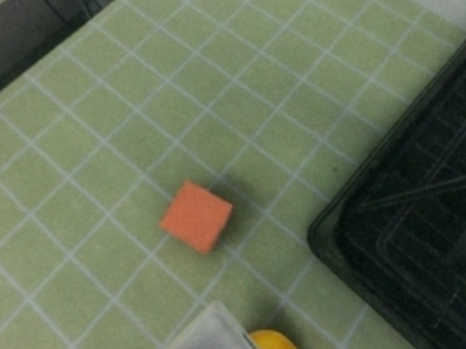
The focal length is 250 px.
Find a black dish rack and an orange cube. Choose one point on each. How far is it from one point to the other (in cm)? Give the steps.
Black dish rack: pixel (445, 170), depth ≈ 19.2 cm
Orange cube: pixel (191, 214), depth ≈ 16.1 cm
Difference across the image ≈ 19.1 cm
Depth difference = 19.2 − 16.1 = 3.1 cm
Total distance = √(difference across the image² + depth difference²) = √(19.1² + 3.1²) = 19.3 cm
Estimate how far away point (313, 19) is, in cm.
24.6
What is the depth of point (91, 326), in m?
0.177
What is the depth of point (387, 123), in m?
0.216
